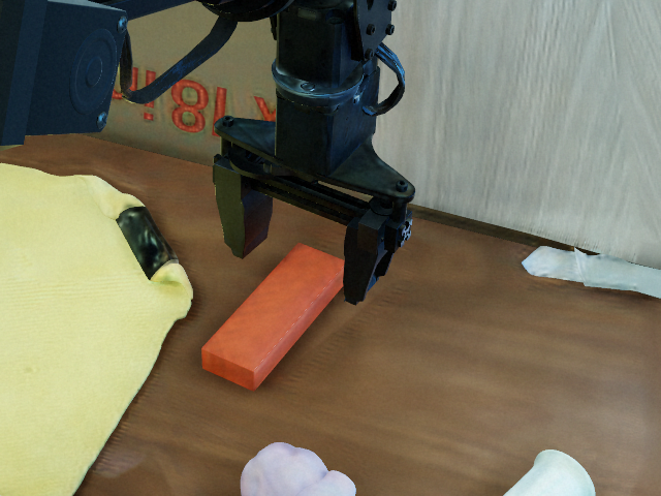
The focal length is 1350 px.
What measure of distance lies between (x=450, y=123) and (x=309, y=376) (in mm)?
151

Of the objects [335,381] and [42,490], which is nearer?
[42,490]

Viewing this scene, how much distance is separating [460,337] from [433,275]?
0.147ft

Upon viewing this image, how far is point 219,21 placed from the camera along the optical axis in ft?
1.720

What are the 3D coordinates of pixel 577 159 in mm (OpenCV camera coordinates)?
(121, -43, 662)

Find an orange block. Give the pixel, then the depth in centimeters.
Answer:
(278, 311), 62.9 centimeters

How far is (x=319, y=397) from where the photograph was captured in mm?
607

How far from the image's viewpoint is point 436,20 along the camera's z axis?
648 mm

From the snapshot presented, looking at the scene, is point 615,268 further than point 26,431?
Yes

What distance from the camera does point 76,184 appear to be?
710mm

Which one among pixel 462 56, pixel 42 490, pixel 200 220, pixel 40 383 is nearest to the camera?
pixel 42 490

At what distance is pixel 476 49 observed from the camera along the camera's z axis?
2.130ft

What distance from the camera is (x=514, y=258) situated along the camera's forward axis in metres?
0.685

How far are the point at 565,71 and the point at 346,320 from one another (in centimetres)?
15.8

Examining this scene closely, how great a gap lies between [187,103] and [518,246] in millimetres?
192

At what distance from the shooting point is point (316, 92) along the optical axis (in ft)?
1.829

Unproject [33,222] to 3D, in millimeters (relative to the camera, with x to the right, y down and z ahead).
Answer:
(-152, -13, 689)

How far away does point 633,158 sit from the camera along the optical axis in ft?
2.138
